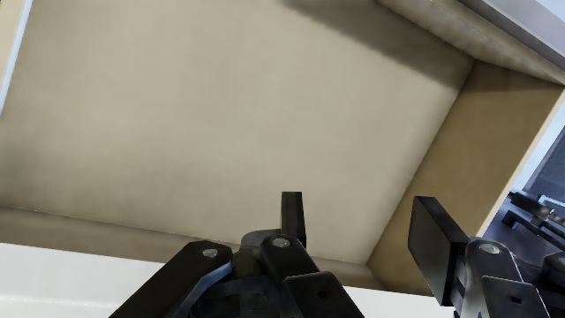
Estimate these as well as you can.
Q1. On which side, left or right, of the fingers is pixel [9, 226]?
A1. I'd say left.

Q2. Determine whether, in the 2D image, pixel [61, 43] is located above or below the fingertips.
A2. In the 2D image, pixel [61, 43] is above the fingertips.

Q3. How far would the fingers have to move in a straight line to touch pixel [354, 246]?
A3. Around 351 mm, I'd say.

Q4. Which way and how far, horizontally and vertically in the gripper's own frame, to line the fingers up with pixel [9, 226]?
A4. It's 218 mm to the left and 72 mm down.

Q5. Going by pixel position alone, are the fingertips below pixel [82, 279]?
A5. No.

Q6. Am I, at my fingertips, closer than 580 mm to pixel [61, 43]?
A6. yes

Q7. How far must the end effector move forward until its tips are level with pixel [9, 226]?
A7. 138 mm from the fingertips.

